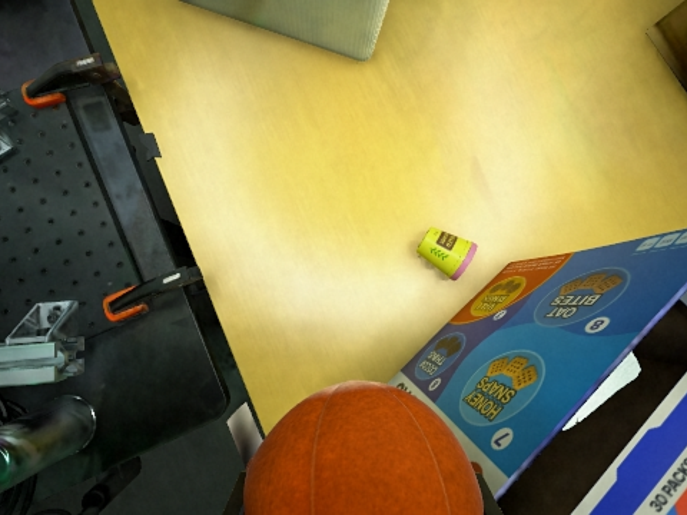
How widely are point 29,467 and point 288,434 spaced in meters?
0.34

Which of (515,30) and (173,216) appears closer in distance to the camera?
(515,30)

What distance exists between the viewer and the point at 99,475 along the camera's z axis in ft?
1.21

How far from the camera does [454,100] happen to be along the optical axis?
0.43m

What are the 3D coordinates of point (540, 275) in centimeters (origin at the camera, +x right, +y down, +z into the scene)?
(19.9, 1.8, 32.1)

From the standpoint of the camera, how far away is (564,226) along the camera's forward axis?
419 millimetres

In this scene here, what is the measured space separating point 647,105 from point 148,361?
28.94 inches

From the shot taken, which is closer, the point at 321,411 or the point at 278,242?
the point at 321,411

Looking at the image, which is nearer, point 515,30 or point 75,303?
point 75,303

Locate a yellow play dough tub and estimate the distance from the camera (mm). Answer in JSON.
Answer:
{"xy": [448, 256], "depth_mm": 362}

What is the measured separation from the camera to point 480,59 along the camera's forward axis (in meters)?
0.44

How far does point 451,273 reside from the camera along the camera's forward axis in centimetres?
36.8

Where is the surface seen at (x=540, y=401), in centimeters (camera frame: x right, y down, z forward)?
(11.5, 8.4, 18.6)

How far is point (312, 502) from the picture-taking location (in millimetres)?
90

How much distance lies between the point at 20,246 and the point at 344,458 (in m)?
0.46

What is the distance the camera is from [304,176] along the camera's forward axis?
40.8cm

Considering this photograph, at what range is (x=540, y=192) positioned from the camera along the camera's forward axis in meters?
0.42

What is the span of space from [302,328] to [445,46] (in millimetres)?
421
